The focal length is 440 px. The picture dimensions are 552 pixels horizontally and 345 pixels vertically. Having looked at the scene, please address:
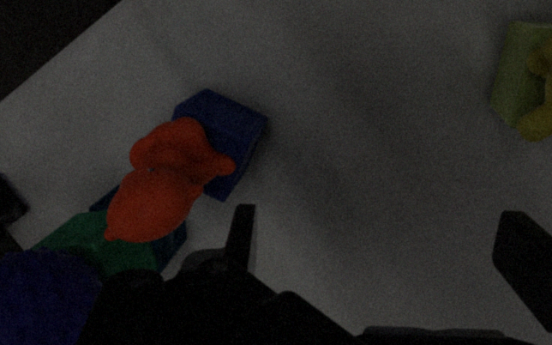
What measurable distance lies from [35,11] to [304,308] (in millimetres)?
1142

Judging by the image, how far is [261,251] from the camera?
0.381 metres

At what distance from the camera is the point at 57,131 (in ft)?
1.239

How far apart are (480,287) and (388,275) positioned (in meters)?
0.071

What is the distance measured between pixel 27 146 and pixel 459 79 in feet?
1.186

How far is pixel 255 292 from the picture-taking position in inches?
3.94

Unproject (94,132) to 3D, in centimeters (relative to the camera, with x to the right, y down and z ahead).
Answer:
(-15.4, -3.4, 37.0)

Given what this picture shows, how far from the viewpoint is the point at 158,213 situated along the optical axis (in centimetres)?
22.9

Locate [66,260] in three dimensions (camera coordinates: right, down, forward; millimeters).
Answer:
(-122, 51, 254)

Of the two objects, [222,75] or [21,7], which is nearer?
[222,75]

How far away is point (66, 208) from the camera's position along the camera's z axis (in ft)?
1.341

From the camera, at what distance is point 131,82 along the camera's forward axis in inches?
13.57

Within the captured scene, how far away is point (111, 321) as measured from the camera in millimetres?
91

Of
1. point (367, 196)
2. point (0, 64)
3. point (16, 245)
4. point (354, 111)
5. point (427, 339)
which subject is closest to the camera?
point (427, 339)

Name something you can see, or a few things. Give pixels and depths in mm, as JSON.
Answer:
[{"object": "orange toy", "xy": [163, 183], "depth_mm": 234}]

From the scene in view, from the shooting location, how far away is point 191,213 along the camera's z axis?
0.381 m

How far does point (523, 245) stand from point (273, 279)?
0.274 meters
